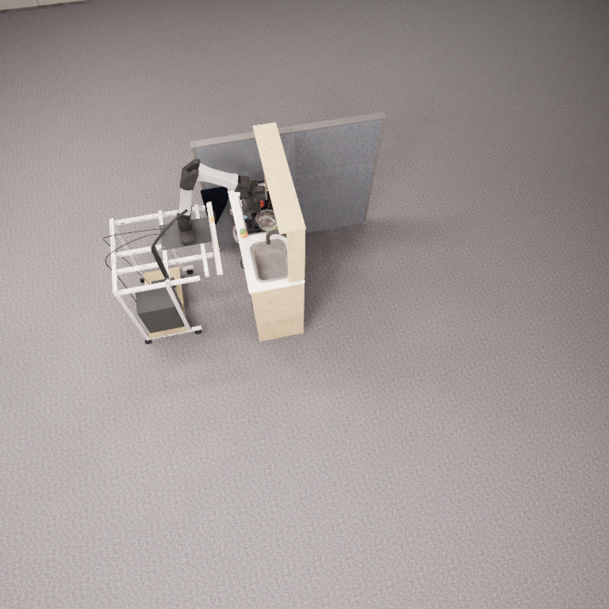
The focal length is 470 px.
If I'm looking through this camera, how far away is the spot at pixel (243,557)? Somewhere near 2.35 m.
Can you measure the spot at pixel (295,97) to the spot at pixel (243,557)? Close to 3.35 m.
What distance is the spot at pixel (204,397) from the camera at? It's roughly 2.73 m from the lens.
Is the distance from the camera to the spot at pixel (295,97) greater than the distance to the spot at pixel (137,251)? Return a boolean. True
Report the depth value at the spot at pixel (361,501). About 2.48 m.
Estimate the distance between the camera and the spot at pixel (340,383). The camera is 2.78 m from the spot at pixel (340,383).
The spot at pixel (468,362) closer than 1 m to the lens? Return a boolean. False
